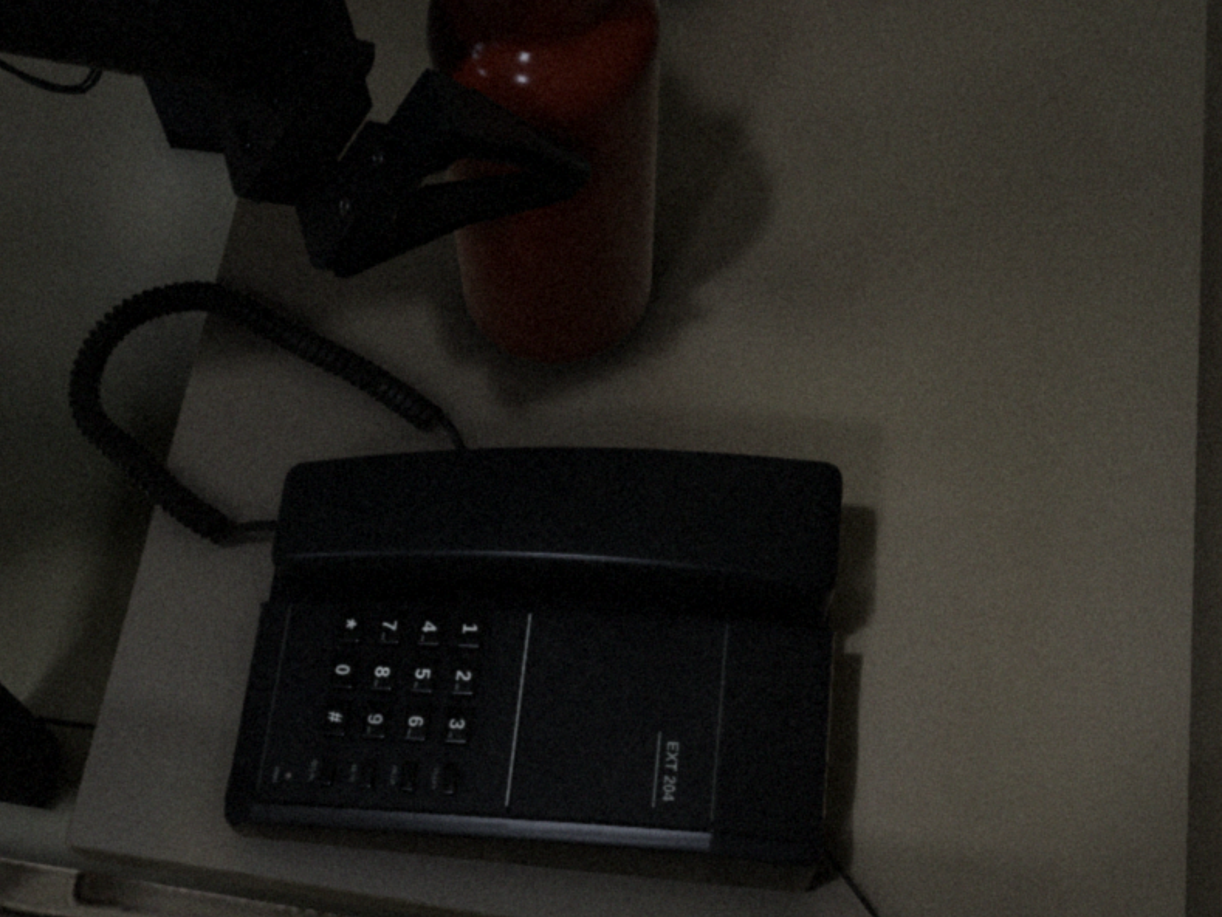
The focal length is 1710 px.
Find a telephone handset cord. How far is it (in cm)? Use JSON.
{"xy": [391, 384], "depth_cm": 64.7}
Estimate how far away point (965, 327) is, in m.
0.65
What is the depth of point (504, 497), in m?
0.56
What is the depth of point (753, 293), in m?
0.66
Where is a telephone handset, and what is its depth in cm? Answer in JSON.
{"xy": [466, 504], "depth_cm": 56.6}
